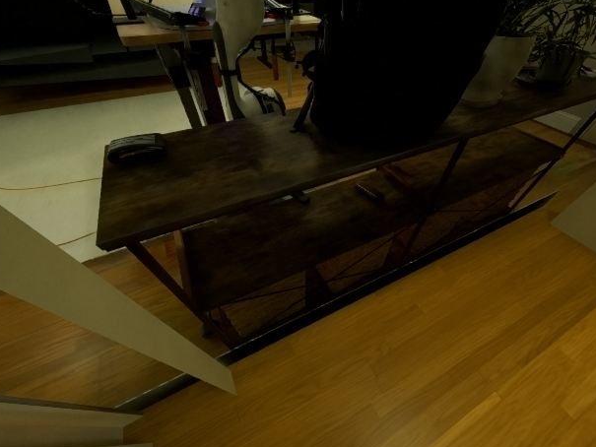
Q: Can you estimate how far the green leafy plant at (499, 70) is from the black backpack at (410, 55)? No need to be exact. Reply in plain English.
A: ~45 centimetres
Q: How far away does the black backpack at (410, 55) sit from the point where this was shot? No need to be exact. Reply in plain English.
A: 42 centimetres.
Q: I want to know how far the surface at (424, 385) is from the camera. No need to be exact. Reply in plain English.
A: I'd estimate 81 centimetres.
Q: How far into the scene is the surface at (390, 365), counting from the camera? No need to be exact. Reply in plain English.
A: Estimated at 86 centimetres.
